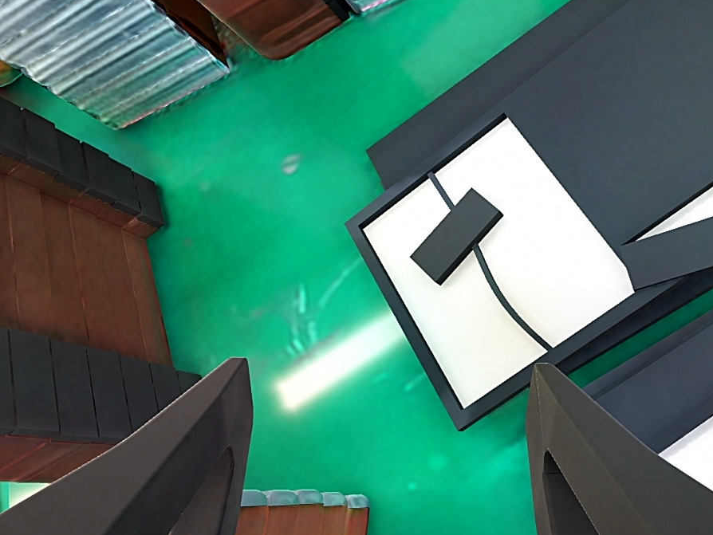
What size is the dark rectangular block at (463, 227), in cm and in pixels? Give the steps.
Real size ≈ 3.5 cm
Opposite edges: (424, 272), (487, 200)
Size in pixels = √((487 - 424)² + (272 - 200)²) = 96 px
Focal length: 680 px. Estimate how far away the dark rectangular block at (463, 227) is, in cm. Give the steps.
Distance from the camera = focal length · real size / size in pixels = 680 · 3.5 / 96 = 24.8 cm
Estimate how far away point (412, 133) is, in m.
0.278
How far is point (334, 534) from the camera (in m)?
0.233
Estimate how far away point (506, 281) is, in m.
0.241
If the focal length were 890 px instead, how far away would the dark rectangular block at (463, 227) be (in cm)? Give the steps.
Distance from the camera = focal length · real size / size in pixels = 890 · 3.5 / 96 = 32.4 cm
